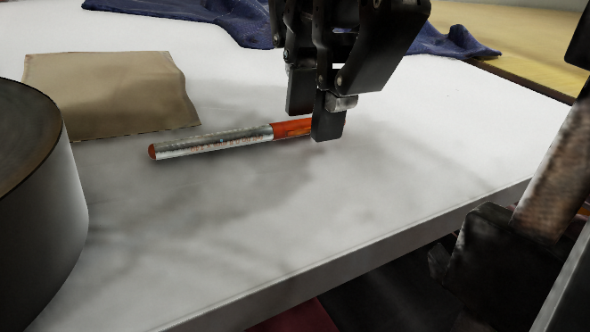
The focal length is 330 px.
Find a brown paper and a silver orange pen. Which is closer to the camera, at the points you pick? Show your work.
Brown paper: pixel (142, 80), depth ≈ 28.2 cm
Silver orange pen: pixel (196, 144), depth ≈ 20.3 cm
Compare the depths: 20.3 < 28.2
Closer: silver orange pen
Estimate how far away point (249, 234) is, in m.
0.16
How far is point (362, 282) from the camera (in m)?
1.00
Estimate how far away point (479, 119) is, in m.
0.33
